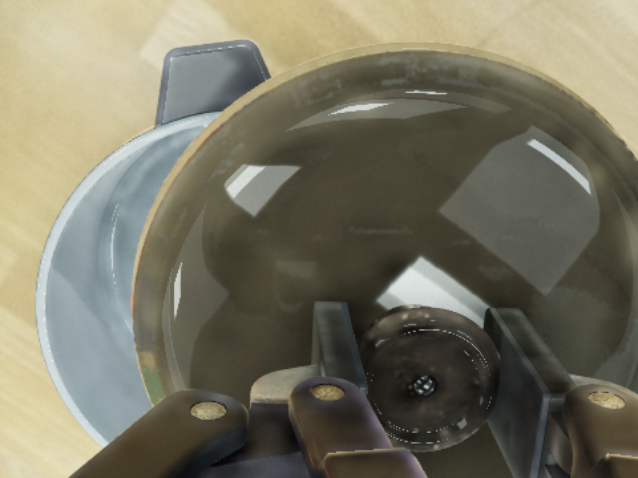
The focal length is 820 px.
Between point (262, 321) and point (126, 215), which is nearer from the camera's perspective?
point (262, 321)

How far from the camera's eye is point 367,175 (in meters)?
0.164

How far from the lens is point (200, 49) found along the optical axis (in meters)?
0.222

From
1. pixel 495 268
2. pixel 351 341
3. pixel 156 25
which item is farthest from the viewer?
pixel 156 25

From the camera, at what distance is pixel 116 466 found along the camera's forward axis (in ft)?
0.339

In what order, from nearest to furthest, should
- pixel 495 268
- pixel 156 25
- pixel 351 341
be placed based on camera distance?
pixel 351 341 → pixel 495 268 → pixel 156 25

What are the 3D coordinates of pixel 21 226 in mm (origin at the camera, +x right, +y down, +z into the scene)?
(-108, -5, 291)

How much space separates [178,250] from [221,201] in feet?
0.047

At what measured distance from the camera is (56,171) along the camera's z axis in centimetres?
28.6

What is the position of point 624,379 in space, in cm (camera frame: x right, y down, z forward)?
(6.7, 3.1, 18.3)

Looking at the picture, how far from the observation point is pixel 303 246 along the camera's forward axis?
0.549 feet

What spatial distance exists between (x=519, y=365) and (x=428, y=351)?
0.017 meters

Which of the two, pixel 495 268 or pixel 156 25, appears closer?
pixel 495 268

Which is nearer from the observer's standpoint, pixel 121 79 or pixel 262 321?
pixel 262 321

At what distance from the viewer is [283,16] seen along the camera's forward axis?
0.904 feet

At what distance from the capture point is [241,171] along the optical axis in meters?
0.164

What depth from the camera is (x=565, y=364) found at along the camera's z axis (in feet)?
0.588

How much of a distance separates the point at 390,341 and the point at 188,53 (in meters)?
0.109

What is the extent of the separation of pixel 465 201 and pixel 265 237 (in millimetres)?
41

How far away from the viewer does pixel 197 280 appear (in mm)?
170

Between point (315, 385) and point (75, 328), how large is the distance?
0.156m

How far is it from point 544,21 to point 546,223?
0.440ft

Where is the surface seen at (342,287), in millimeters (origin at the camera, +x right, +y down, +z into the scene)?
(5, 10, 170)
